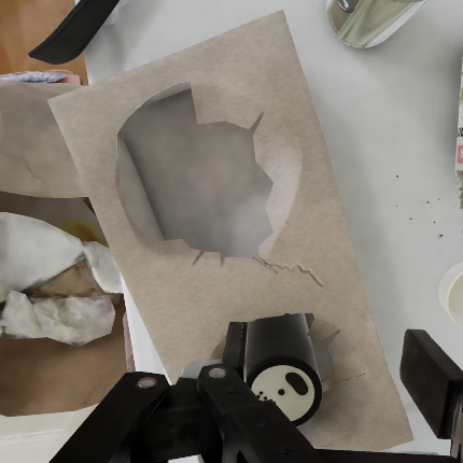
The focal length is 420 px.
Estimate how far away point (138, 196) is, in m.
0.252
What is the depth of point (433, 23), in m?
0.245
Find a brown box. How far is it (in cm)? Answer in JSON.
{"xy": [264, 236], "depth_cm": 27.2}
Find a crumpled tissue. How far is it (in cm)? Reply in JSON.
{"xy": [88, 323], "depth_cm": 52.8}
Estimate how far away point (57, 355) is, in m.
0.536
